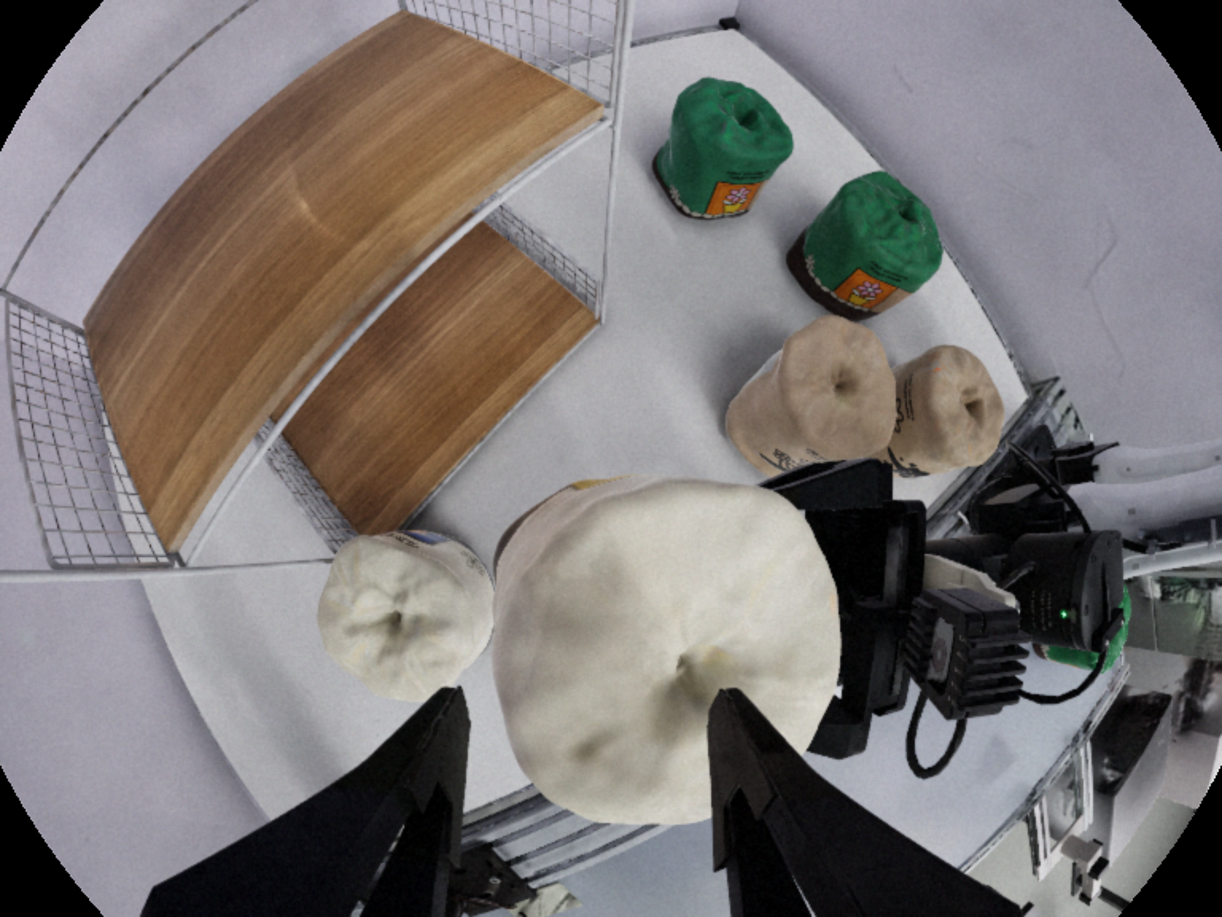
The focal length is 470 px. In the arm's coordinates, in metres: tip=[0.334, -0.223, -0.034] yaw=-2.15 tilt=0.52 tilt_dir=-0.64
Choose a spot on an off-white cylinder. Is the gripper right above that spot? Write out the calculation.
Off-white cylinder: at (385, 628)
Going straight down, the gripper lands at: (588, 684)
Gap right in the picture ≈ -0.138 m
Gap up in the picture ≈ -0.040 m, after correcting for the viewing angle (in raw pixels, the point is above the landing spot)
Picture right, in the arm's axes = (cos(yaw), sin(yaw)) = (cos(-2.15), sin(-2.15)) = (-0.547, -0.837)
Picture up, in the arm's axes = (-sin(yaw), cos(yaw)) = (0.837, -0.547)
Move = gap right * picture right + gap up * picture up = -0.138 * (-0.547, -0.837) + (-0.040) * (0.837, -0.547) = (0.042, 0.137) m
Goal = tip + move = (0.334, -0.223) + (0.042, 0.137) = (0.376, -0.086) m
Length of the move = sqrt(0.042^2 + 0.137^2) = 0.143 m
Lined up (within 0.02 m)? 0.143 >= 0.02, so no
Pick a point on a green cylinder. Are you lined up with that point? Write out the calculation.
Green cylinder: at (850, 268)
Going straight down, the gripper lands at: (588, 684)
Gap right in the picture ≈ 0.233 m
Gap up in the picture ≈ 0.261 m
Picture right, in the arm's axes = (cos(yaw), sin(yaw)) = (cos(-2.15), sin(-2.15)) = (-0.547, -0.837)
Picture up, in the arm's axes = (-sin(yaw), cos(yaw)) = (0.837, -0.547)
Move = gap right * picture right + gap up * picture up = 0.233 * (-0.547, -0.837) + 0.261 * (0.837, -0.547) = (0.091, -0.338) m
Goal = tip + move = (0.334, -0.223) + (0.091, -0.338) = (0.425, -0.561) m
Length of the move = sqrt(0.091^2 + (-0.338)^2) = 0.350 m
Lined up (within 0.02 m)? 0.350 >= 0.02, so no
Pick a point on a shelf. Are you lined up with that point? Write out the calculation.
Shelf: at (374, 174)
Going straight down, the gripper lands at: (588, 684)
Gap right in the picture ≈ -0.101 m
Gap up in the picture ≈ 0.189 m
Picture right, in the arm's axes = (cos(yaw), sin(yaw)) = (cos(-2.15), sin(-2.15)) = (-0.547, -0.837)
Picture up, in the arm's axes = (-sin(yaw), cos(yaw)) = (0.837, -0.547)
Move = gap right * picture right + gap up * picture up = -0.101 * (-0.547, -0.837) + 0.189 * (0.837, -0.547) = (0.213, -0.019) m
Goal = tip + move = (0.334, -0.223) + (0.213, -0.019) = (0.547, -0.242) m
Length of the move = sqrt(0.213^2 + (-0.019)^2) = 0.214 m
Lined up (within 0.02 m)? 0.214 >= 0.02, so no
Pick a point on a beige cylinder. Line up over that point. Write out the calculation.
Beige cylinder: at (853, 398)
Going straight down, the gripper lands at: (588, 684)
Gap right in the picture ≈ 0.196 m
Gap up in the picture ≈ 0.128 m
Picture right, in the arm's axes = (cos(yaw), sin(yaw)) = (cos(-2.15), sin(-2.15)) = (-0.547, -0.837)
Picture up, in the arm's axes = (-sin(yaw), cos(yaw)) = (0.837, -0.547)
Move = gap right * picture right + gap up * picture up = 0.196 * (-0.547, -0.837) + 0.128 * (0.837, -0.547) = (0.000, -0.234) m
Goal = tip + move = (0.334, -0.223) + (0.000, -0.234) = (0.334, -0.457) m
Length of the move = sqrt(0.000^2 + (-0.234)^2) = 0.234 m
Already lined up (within 0.02 m)? 0.234 >= 0.02, so no
